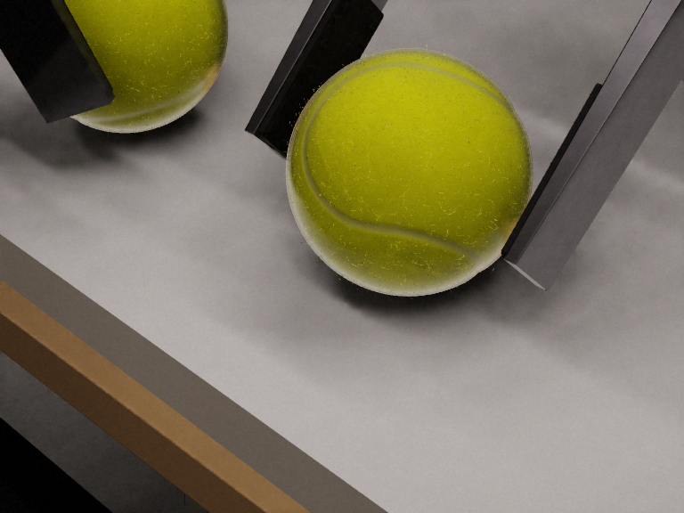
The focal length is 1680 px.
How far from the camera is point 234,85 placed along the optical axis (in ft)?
1.907

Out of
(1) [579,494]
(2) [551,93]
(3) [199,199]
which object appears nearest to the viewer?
(1) [579,494]

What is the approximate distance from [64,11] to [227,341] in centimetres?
11.1

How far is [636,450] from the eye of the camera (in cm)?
42.2

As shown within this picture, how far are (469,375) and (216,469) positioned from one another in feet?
0.237

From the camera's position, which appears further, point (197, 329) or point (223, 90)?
point (223, 90)

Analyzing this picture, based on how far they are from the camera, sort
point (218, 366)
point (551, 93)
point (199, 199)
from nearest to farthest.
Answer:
point (218, 366), point (199, 199), point (551, 93)

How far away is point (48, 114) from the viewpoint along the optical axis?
511 millimetres

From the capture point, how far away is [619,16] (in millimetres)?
612

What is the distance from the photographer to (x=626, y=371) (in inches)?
17.60

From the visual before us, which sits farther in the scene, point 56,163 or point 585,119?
point 56,163

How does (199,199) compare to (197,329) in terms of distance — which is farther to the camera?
(199,199)

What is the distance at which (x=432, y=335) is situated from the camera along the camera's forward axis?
46.3 centimetres

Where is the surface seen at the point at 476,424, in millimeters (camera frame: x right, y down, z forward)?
(34, 43, 432)

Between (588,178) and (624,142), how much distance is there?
1.5cm

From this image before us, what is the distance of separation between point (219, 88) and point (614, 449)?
0.722 ft

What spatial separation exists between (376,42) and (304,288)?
14.9 cm

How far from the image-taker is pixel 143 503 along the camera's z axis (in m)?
1.054

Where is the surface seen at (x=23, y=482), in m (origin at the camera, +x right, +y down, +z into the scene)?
(-0.130, 0.092, 0.686)

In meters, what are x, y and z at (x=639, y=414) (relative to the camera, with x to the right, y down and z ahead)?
(0.076, 0.041, 0.433)

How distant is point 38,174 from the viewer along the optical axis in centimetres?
53.9

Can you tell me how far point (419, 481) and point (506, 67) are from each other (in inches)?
8.33

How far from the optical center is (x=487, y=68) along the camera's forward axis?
0.584m
